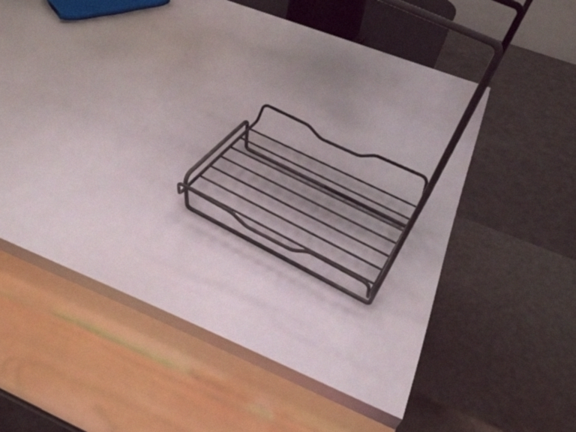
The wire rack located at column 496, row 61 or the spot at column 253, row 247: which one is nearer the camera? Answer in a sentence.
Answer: I'd say the wire rack located at column 496, row 61.
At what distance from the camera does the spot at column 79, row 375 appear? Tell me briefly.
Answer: Around 41.0 centimeters.
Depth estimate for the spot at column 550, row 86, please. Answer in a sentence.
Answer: It's about 192.4 centimeters away.
